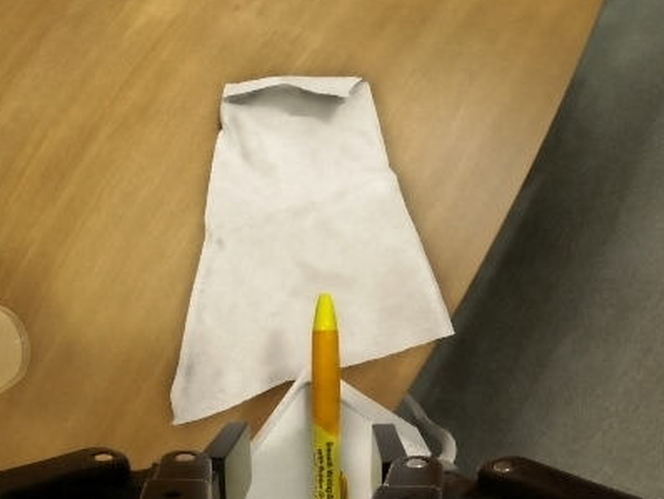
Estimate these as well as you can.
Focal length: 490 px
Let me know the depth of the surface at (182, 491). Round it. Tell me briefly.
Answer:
Its depth is about 7 centimetres.
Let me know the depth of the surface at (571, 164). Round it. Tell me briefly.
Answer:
Its depth is about 47 centimetres.
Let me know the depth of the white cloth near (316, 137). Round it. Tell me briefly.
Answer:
Its depth is about 30 centimetres.
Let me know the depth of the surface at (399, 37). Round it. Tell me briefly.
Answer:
Its depth is about 31 centimetres.
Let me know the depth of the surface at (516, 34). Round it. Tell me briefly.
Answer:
Its depth is about 31 centimetres.
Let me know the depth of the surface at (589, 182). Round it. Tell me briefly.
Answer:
Its depth is about 41 centimetres.
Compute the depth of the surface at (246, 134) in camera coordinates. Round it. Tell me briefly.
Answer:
It's about 30 centimetres away.
